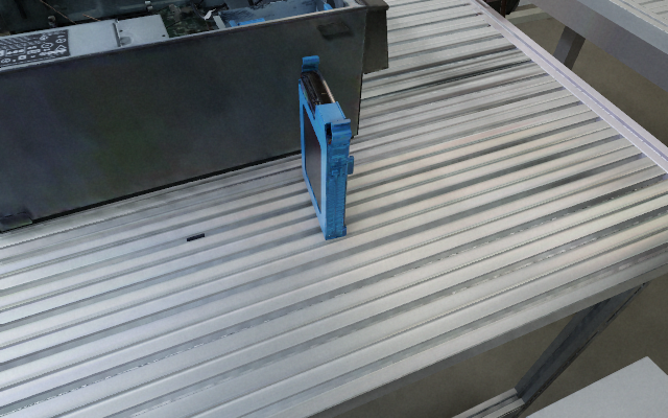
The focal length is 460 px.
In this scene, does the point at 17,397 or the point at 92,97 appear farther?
the point at 92,97

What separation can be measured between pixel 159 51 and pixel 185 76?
35 mm

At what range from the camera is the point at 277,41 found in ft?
1.519

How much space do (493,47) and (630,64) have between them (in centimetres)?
31.4

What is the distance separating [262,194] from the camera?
1.785 feet

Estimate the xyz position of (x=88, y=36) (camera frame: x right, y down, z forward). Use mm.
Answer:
(-229, -161, 434)

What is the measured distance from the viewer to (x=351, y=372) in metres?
0.410

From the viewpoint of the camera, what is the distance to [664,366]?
1.274 m

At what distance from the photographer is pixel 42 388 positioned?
392 millimetres

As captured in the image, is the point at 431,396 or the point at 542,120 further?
the point at 431,396

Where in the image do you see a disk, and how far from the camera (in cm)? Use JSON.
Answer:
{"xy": [331, 152], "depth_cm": 40.7}

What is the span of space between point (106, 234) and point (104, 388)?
0.180 meters

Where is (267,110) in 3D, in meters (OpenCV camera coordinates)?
(-0.074, -0.110, 0.518)

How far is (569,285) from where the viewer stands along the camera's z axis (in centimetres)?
48.3

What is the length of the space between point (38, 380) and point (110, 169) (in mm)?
211

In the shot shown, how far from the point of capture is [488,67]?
737mm

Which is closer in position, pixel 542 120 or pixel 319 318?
pixel 319 318

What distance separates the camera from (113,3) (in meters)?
0.750
